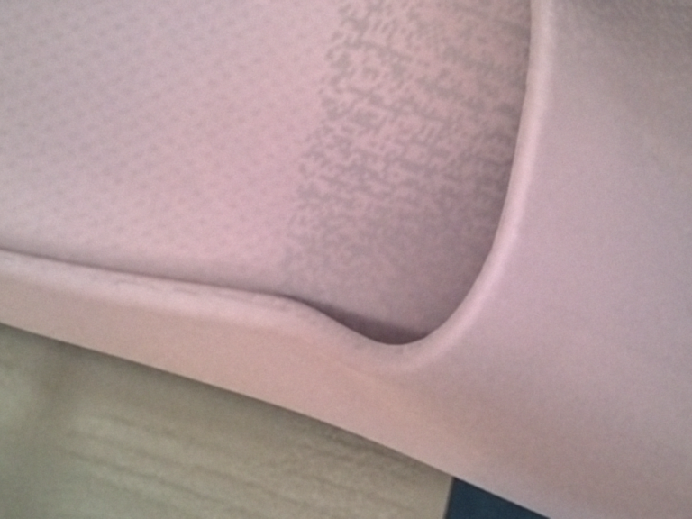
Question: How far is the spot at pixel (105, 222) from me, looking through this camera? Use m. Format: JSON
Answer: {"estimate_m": 0.458}

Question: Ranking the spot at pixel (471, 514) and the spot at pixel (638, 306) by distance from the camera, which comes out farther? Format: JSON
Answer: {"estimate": "spot at pixel (471, 514)"}

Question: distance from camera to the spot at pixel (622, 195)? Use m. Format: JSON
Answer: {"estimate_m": 0.406}

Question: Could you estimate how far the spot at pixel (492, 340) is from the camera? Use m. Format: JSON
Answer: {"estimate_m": 0.403}

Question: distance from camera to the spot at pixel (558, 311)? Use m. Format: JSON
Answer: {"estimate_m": 0.403}

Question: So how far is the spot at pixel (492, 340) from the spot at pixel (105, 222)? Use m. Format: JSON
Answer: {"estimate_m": 0.085}

